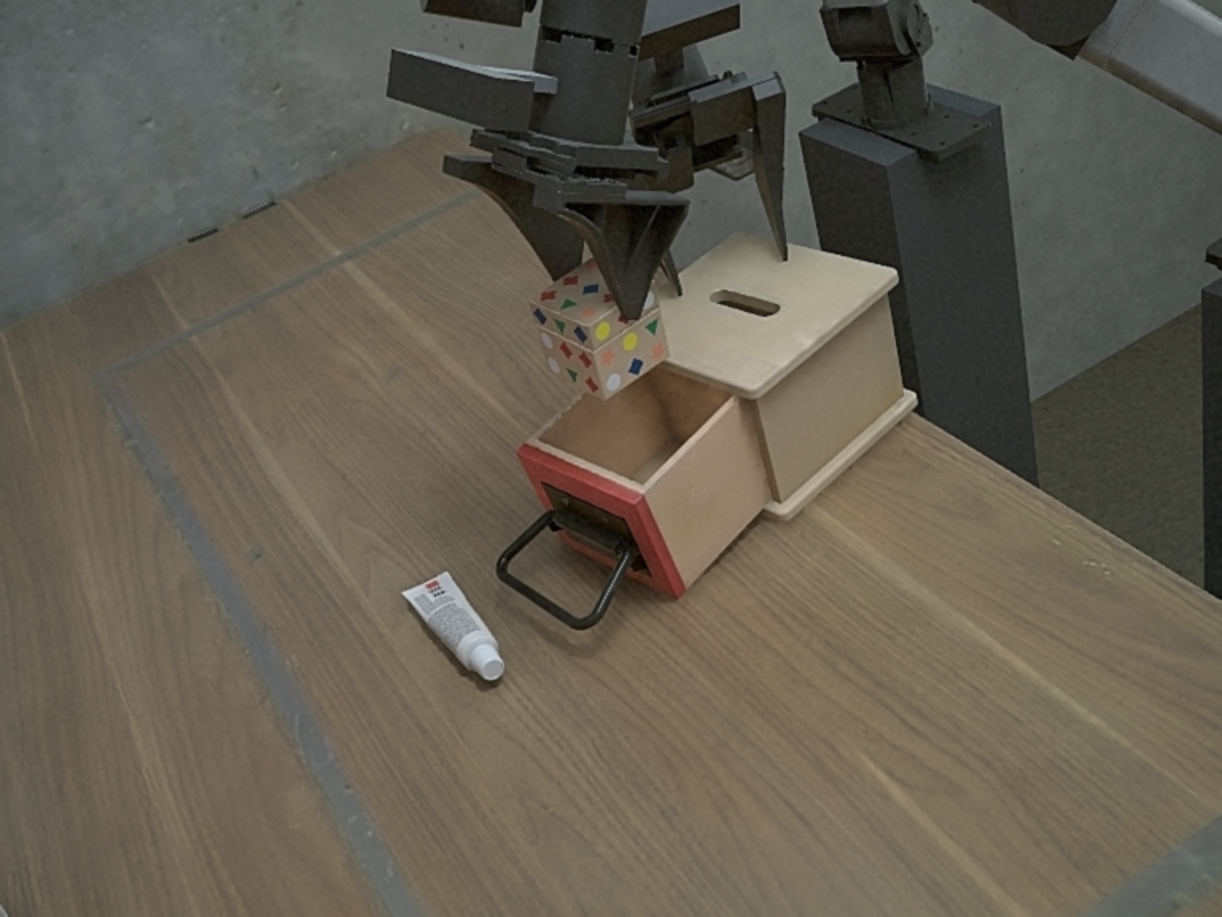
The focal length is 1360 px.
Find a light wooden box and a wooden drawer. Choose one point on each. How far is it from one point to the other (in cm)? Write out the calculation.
Light wooden box: pixel (807, 394), depth ≈ 88.8 cm
Wooden drawer: pixel (646, 507), depth ≈ 82.6 cm
Gap across the image ≈ 12.8 cm
Depth gap = 88.8 − 82.6 = 6.2 cm
Distance = √(gap across the image² + depth gap²) = √(12.8² + 6.2²) = 14.2 cm
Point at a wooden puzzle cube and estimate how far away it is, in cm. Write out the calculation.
Position in the image: (575, 311)
Edges: (567, 273), (636, 378)
Span in the image = √((636 − 567)² + (378 − 273)²) = 126 px
True span ≈ 7.7 cm
Depth = focal length × true span / span in the image = 1360 × 7.7 / 126 = 83.1 cm
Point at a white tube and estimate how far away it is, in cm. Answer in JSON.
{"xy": [431, 599], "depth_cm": 91.5}
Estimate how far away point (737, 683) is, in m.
0.802
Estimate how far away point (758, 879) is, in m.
0.692
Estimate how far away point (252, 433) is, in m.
1.182
